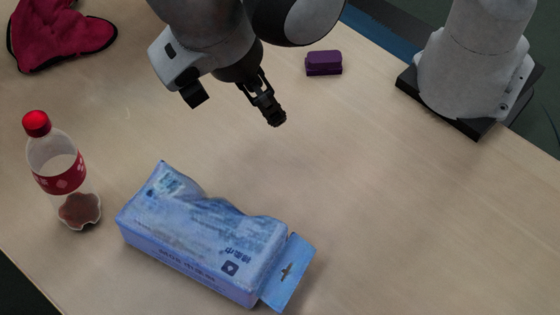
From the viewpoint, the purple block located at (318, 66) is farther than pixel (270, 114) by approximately 28.1 cm.
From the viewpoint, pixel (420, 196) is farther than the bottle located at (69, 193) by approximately 14.5 cm.
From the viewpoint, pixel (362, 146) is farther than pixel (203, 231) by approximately 17.1 cm.
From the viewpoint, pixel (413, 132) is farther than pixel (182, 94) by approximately 30.2 cm.
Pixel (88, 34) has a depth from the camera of 108.5 cm.
